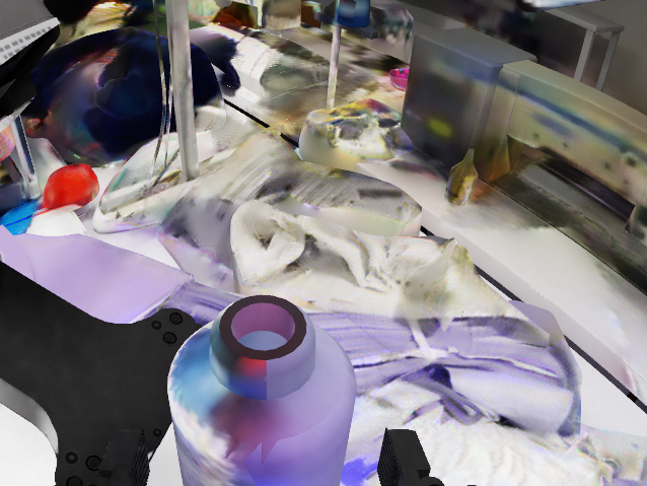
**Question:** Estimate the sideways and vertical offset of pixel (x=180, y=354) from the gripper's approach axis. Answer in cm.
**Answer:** In gripper coordinates, pointing the fingers straight at pixel (x=180, y=354) calls for a shift of 2.4 cm left and 2.4 cm up.

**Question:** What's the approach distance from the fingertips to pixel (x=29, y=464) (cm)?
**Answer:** Along the tool axis, pixel (x=29, y=464) sits beyond the tool tip by 24.7 cm.

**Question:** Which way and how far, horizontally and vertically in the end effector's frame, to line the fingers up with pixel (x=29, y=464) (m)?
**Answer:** To center pixel (x=29, y=464) on the tool axis, the gripper moves 0.242 m left and 0.256 m down.

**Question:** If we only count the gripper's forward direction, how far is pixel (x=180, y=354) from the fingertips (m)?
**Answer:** The gripper's remaining advance to be level with pixel (x=180, y=354) is 0.012 m.

